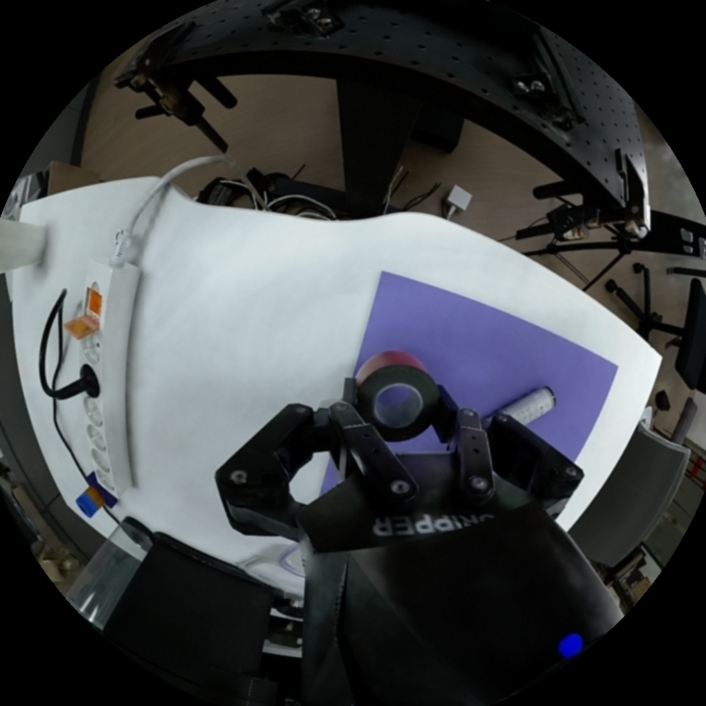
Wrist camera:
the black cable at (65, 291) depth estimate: 13.9 cm
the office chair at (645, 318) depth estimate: 78.0 cm
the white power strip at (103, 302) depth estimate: 15.3 cm
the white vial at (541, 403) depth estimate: 19.2 cm
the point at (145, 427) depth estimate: 23.0 cm
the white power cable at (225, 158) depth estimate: 20.7 cm
